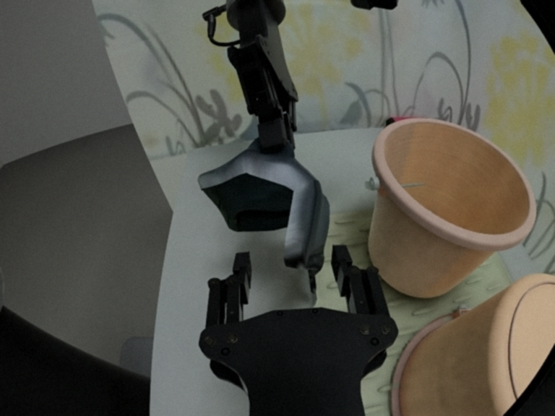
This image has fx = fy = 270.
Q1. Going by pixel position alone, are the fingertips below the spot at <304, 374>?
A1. No.

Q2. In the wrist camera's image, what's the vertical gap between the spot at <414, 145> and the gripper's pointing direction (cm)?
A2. Estimate: 3.0 centimetres up.

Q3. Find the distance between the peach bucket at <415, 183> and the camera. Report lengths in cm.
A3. It's about 35.4 centimetres away.

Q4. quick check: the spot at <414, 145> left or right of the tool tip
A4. That's right.

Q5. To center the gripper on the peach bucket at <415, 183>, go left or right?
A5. Right.

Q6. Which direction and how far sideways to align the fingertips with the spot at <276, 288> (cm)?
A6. Should be 0.8 centimetres left.

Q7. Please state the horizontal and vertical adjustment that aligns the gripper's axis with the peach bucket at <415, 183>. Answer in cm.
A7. Go 19.3 centimetres right and 3.1 centimetres down.

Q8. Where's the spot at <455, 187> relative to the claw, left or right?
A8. The spot at <455, 187>? right.

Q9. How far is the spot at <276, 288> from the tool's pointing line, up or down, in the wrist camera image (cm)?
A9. Just 14.2 centimetres down.

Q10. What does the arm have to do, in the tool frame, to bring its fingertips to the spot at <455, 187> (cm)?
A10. It's 24.6 centimetres right, 2.1 centimetres down and 15.5 centimetres forward in the gripper's frame.

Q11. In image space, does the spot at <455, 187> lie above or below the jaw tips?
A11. The spot at <455, 187> appears above the jaw tips in the photo.

